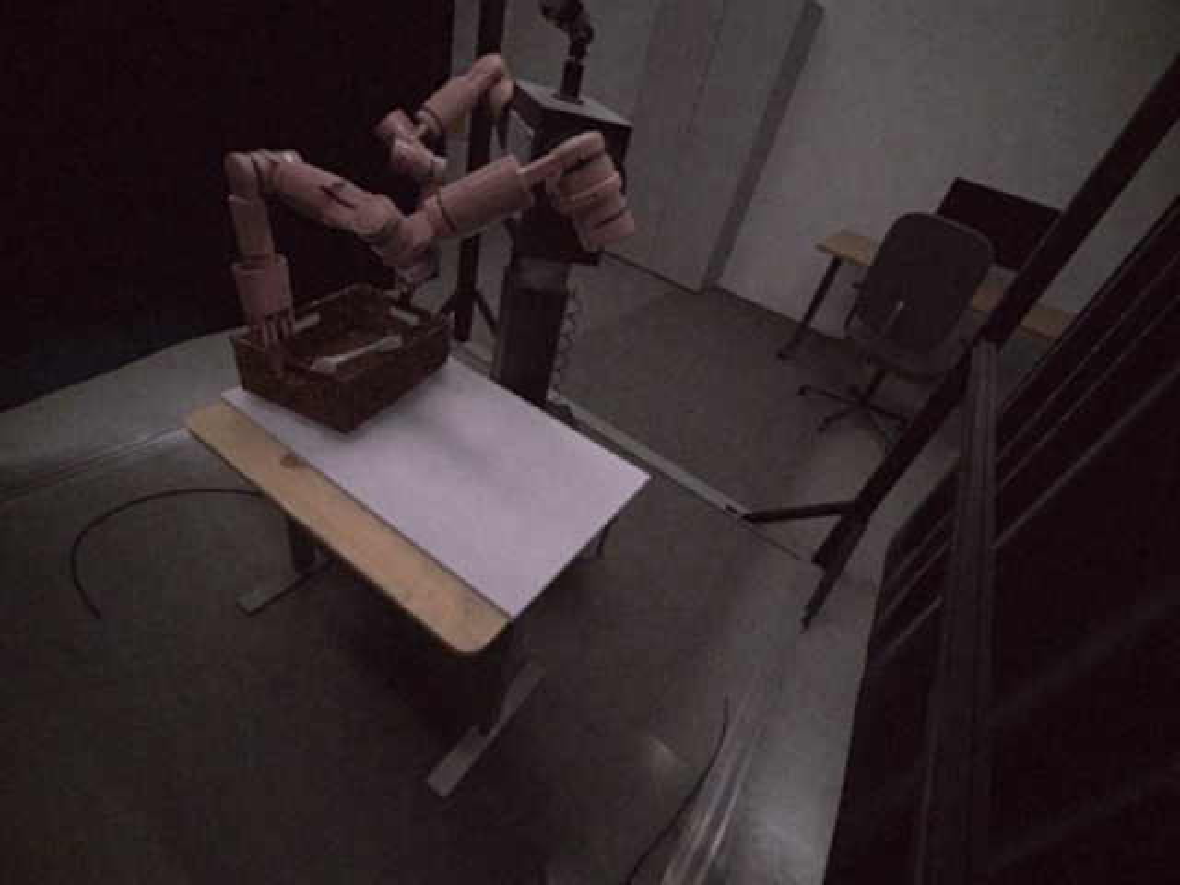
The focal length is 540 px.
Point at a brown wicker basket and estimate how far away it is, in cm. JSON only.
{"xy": [360, 386], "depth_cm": 106.6}
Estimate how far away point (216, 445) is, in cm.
104.8
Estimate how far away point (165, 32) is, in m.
1.746
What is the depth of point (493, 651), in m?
1.115
